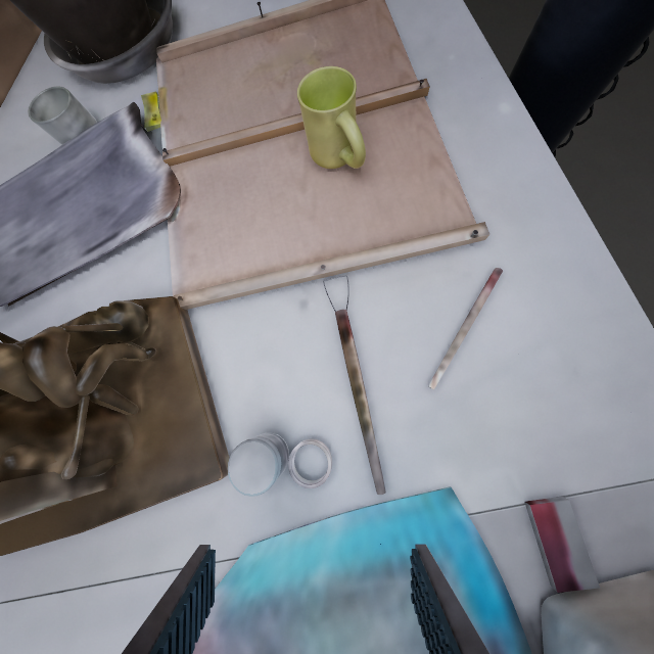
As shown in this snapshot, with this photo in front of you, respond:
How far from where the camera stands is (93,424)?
0.319 metres

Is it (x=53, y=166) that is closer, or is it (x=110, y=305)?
(x=110, y=305)

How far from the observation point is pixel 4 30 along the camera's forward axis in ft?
1.844

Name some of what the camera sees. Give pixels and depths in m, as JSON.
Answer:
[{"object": "grey sheet", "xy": [124, 176], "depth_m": 0.464}, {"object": "yellow-green mug", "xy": [334, 97], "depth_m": 0.389}, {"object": "small jar", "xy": [255, 471], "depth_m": 0.288}, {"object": "small rectangular block", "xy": [570, 553], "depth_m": 0.278}]

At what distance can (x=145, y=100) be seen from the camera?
0.519 metres

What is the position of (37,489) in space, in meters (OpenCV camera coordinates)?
(-0.282, 0.158, 0.257)

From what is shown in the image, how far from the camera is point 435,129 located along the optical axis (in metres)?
0.427

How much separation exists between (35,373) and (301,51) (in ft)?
2.168

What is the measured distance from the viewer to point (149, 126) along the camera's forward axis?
1.634ft

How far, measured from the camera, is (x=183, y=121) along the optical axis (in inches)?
19.43

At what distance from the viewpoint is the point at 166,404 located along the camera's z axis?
34.6 centimetres

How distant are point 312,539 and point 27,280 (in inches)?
23.24

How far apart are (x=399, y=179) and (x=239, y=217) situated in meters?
0.260

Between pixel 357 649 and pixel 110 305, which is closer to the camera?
pixel 357 649

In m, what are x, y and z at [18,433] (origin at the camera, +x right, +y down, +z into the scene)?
(-0.319, 0.110, 0.273)

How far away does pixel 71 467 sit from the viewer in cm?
27.3

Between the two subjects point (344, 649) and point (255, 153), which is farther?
point (255, 153)

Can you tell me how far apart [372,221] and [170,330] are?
334 mm
